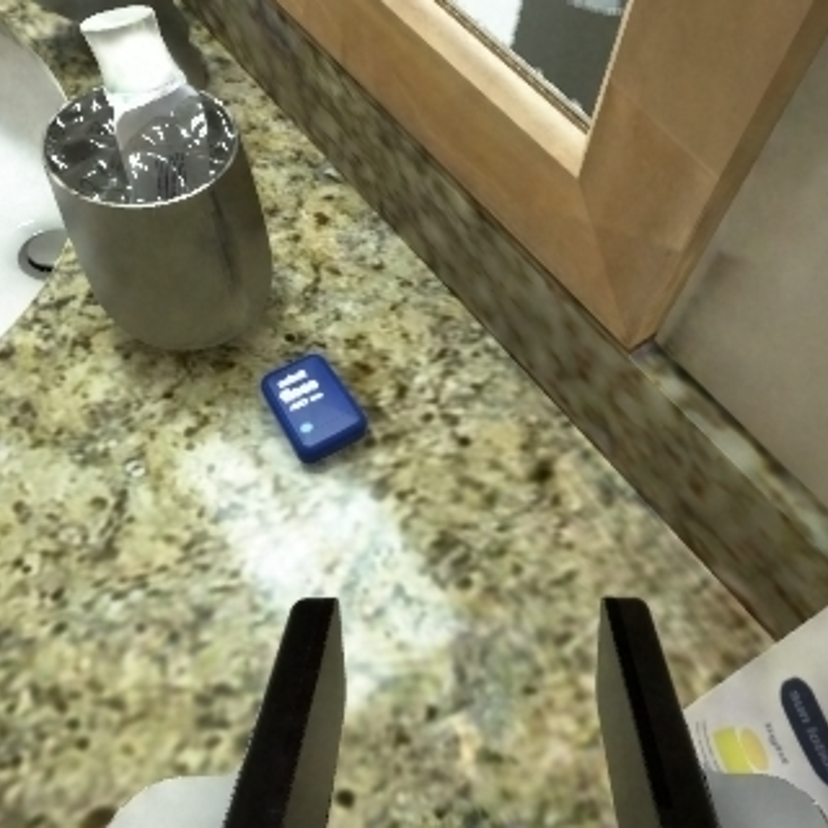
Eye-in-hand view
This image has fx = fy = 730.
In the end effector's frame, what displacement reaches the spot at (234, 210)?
4.1 in left; 0.5 in up; 9.5 in forward.
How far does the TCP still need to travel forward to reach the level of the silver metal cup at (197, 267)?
9.2 in.
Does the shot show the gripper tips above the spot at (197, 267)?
No.
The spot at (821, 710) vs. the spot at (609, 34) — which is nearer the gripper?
The spot at (821, 710).
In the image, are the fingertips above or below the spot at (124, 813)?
Above.
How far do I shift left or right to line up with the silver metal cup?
4.7 in left.
